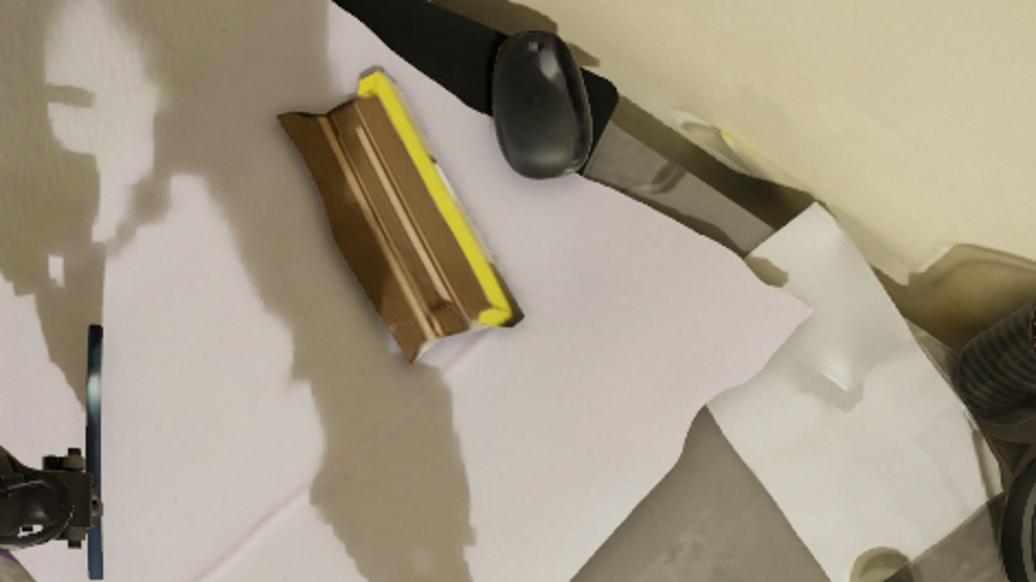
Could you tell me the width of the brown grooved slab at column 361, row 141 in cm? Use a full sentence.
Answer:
The span of the brown grooved slab at column 361, row 141 from edge to edge is 7.6 centimeters.
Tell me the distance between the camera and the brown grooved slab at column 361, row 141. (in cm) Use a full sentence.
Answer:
The brown grooved slab at column 361, row 141 has a depth from the camera of 61.1 centimeters.
